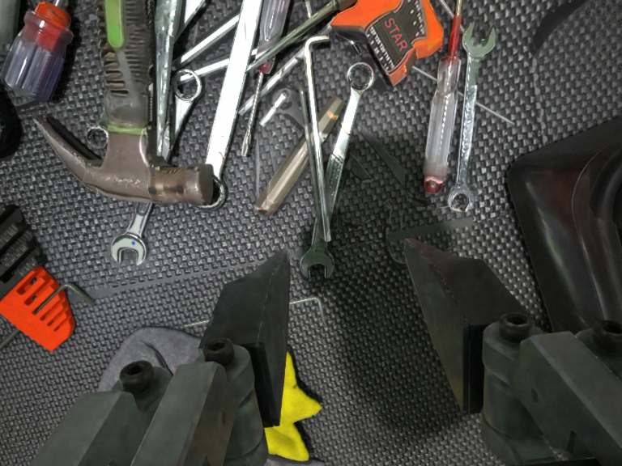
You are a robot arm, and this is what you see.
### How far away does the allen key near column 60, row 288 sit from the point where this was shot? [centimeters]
30 cm

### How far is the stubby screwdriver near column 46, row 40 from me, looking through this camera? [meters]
0.25 m

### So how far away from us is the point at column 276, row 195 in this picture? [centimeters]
28 cm

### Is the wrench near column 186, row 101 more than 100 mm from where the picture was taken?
yes

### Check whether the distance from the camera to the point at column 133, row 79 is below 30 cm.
yes

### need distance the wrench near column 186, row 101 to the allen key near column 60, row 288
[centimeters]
15 cm

